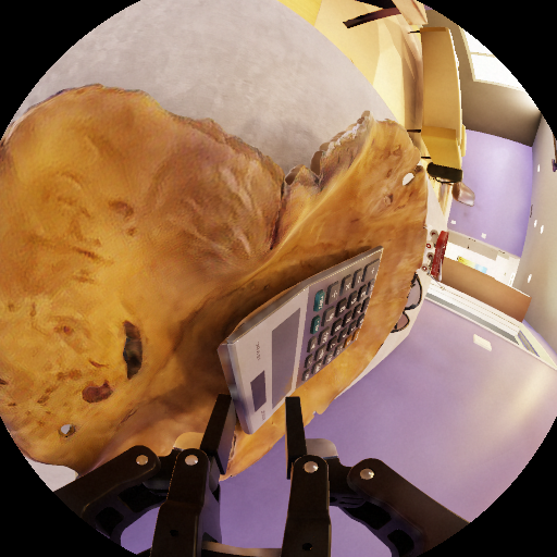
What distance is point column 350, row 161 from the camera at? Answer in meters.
Roughly 0.070 m.
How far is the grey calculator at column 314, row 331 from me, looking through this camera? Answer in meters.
Roughly 0.124 m.
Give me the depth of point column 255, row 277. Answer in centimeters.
Roughly 10.8 cm.
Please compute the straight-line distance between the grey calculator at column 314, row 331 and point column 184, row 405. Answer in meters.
Roughly 0.090 m.
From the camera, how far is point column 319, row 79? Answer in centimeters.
Roughly 9.5 cm.
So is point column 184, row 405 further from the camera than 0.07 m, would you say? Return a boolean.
True
